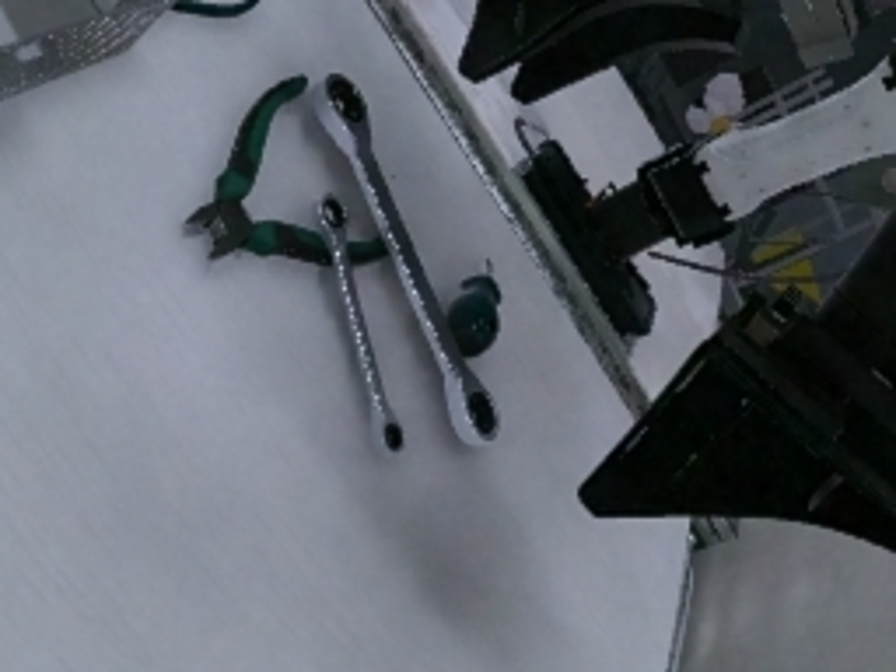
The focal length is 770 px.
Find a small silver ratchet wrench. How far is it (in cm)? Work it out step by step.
Position in the image: (348, 285)
Edge pixels: (324, 196), (394, 454)
Apparent span = √((394 - 324)² + (454 - 196)²) = 267 px
Real span ≈ 13.9 cm
Depth = focal length × real span / apparent span = 770 × 13.9 / 267 = 40.1 cm
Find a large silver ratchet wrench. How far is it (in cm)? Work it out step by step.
Position in the image: (327, 99)
Edge pixels: (327, 77), (486, 440)
Apparent span = √((486 - 327)² + (440 - 77)²) = 396 px
Real span ≈ 23.1 cm
Depth = focal length × real span / apparent span = 770 × 23.1 / 396 = 44.9 cm
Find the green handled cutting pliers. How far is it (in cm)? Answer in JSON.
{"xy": [292, 239], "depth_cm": 38.1}
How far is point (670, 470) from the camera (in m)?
0.25
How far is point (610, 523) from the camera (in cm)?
55.0
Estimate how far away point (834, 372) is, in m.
0.22
